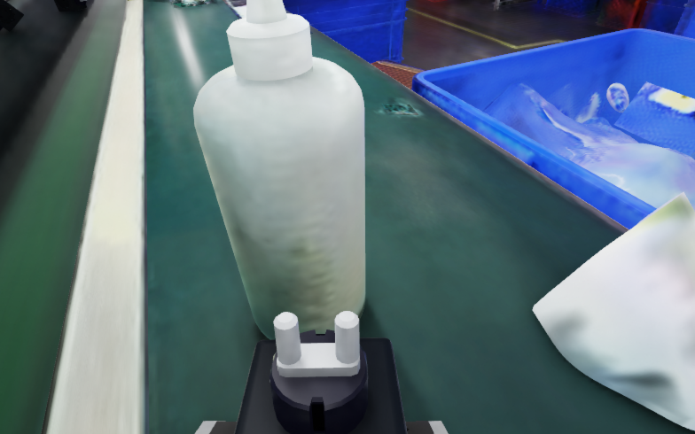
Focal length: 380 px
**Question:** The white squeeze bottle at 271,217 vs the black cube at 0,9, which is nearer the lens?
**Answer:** white squeeze bottle

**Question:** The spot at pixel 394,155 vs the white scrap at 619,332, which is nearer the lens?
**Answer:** white scrap at 619,332

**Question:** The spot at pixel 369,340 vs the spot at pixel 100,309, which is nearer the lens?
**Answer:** spot at pixel 369,340

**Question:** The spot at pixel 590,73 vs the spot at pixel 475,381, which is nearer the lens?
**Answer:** spot at pixel 475,381

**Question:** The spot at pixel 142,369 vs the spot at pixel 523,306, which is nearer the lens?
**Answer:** spot at pixel 142,369

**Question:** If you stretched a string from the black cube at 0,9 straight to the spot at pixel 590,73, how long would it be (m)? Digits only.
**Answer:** 1.423

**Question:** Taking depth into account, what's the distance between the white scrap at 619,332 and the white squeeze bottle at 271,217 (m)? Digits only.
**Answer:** 0.183

